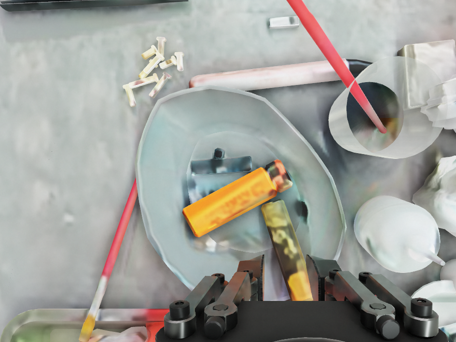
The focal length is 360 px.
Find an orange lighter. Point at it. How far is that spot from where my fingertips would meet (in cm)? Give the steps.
Where the fingertips would meet: pixel (285, 259), depth ~ 23.1 cm
Orange lighter: pixel (232, 202), depth ~ 26.2 cm
Forward = object depth - fingertip depth = 26.2 - 23.1 = 3.1 cm
Right of the fingertips ~ -3.7 cm
Down from the fingertips ~ -3.5 cm
Total distance = sqrt(forward**2 + right**2 + down**2) = sqrt(3.1**2 + (-3.7)**2 + (-3.5)**2) = 6.0 cm
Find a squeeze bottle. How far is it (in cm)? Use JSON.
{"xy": [399, 225], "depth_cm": 22.1}
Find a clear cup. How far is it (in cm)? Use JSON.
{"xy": [367, 111], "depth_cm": 23.3}
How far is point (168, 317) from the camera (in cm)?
11.3
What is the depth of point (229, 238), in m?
0.278
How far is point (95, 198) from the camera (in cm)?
27.9
